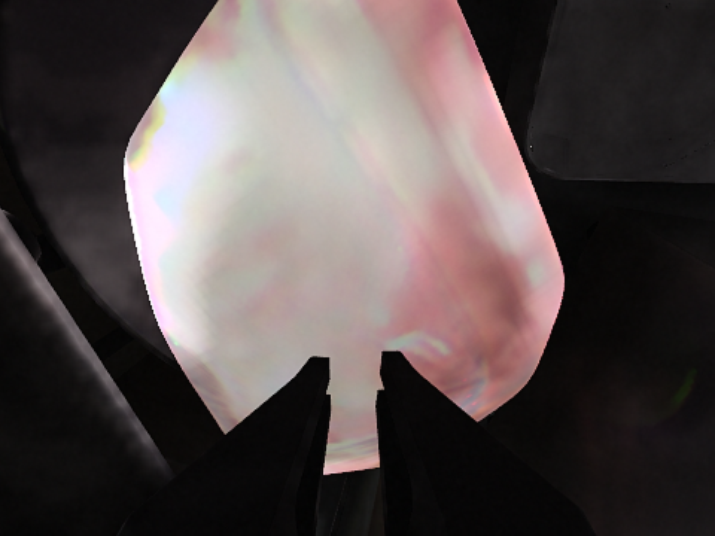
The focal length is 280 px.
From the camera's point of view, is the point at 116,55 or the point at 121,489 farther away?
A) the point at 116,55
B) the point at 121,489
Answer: A)
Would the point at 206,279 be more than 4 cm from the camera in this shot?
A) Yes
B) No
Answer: A)
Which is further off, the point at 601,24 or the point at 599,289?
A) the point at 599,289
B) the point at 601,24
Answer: A)
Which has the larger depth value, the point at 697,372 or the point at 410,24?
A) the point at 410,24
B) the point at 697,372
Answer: B)
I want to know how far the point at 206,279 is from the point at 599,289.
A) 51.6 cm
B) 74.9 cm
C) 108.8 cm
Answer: A)
